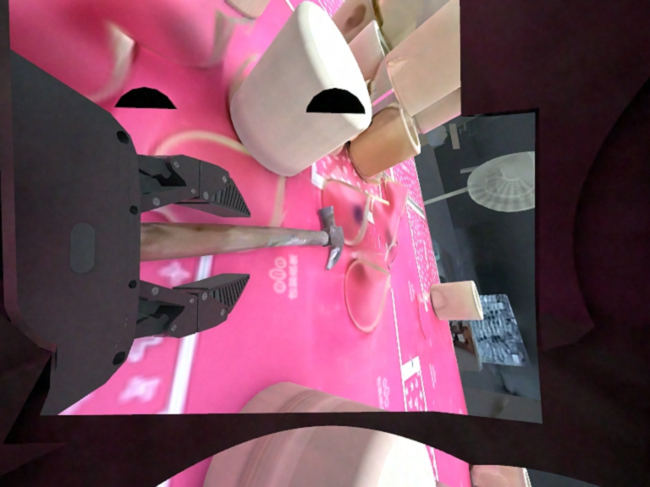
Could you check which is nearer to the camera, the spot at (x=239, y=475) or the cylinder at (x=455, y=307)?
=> The spot at (x=239, y=475).
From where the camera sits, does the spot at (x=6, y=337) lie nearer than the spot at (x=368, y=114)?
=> Yes.
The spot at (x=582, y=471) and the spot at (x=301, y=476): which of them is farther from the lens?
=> It's the spot at (x=301, y=476).
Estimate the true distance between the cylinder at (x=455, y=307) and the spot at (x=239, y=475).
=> About 0.709 meters.
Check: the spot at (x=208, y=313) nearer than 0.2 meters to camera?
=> Yes.
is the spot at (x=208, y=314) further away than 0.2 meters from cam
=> No.
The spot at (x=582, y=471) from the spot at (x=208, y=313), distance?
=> ~0.156 meters
